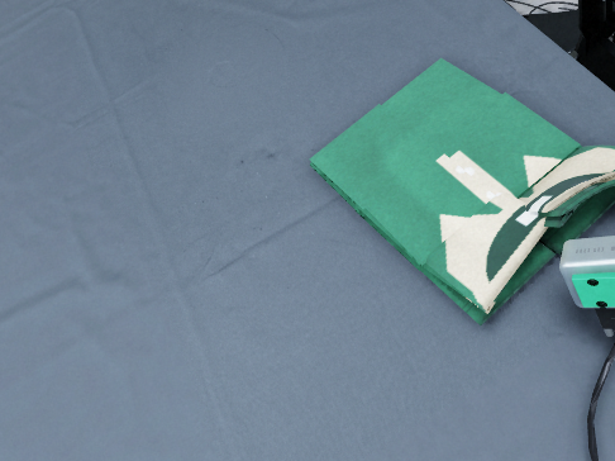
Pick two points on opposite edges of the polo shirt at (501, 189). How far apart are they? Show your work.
Actual size: about 21.4 cm
Edges: (410, 82), (556, 254)
Apparent size = sqrt((556 - 410)^2 + (254 - 82)^2) = 226 px
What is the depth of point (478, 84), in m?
0.471
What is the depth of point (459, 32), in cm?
53.2
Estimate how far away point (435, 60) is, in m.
0.522
